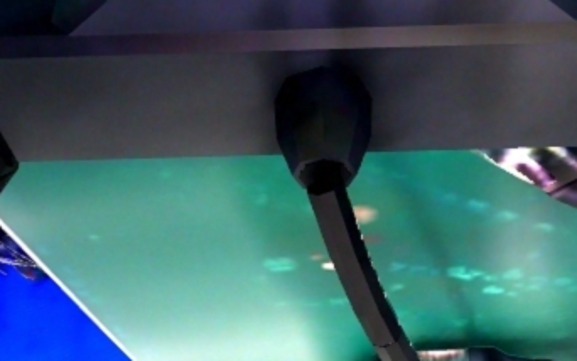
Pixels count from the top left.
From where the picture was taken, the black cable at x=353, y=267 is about 7.7 centimetres away.
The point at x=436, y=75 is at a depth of 7.9 centimetres.
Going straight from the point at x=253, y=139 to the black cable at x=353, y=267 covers 2.0 centimetres.
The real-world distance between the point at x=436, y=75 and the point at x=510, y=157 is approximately 6.3 centimetres.
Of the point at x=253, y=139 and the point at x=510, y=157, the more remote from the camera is the point at x=510, y=157.
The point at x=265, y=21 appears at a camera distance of 7.5 centimetres.
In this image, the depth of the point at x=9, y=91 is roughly 8.2 centimetres.
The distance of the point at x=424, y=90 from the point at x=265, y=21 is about 1.8 centimetres.
